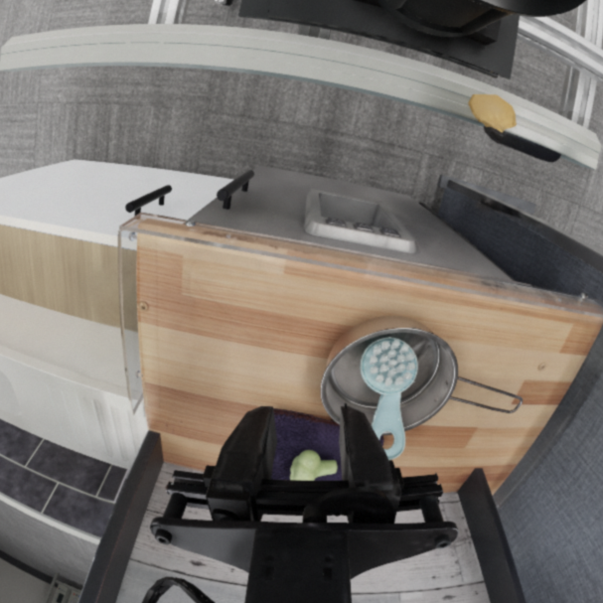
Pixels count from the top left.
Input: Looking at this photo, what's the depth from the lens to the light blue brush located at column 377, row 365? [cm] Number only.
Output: 25.0
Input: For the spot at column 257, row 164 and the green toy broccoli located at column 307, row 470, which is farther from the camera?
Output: spot at column 257, row 164
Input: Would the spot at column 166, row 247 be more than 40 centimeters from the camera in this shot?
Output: no
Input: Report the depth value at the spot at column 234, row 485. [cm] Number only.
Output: 11.1
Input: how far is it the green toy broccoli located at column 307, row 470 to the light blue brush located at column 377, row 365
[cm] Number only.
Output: 11.7
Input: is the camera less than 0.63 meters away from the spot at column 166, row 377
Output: yes
